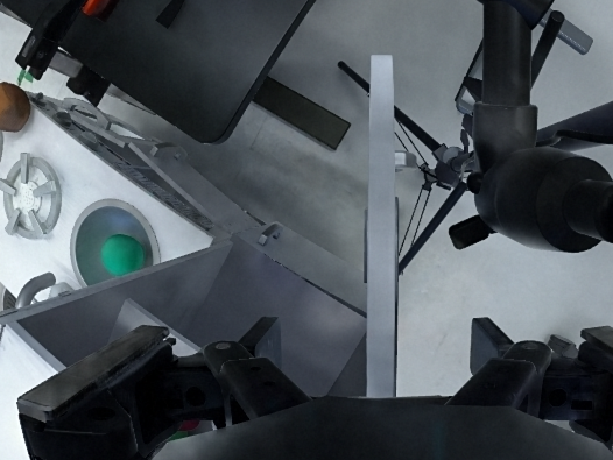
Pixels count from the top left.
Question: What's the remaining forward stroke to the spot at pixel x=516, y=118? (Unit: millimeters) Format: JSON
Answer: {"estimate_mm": 16}

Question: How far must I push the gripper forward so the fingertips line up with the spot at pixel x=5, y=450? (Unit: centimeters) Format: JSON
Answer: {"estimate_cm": 2.1}

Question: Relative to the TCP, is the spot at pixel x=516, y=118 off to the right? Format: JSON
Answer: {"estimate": true}

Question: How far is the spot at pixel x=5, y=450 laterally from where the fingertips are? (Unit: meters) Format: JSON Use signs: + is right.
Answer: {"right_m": -0.243}

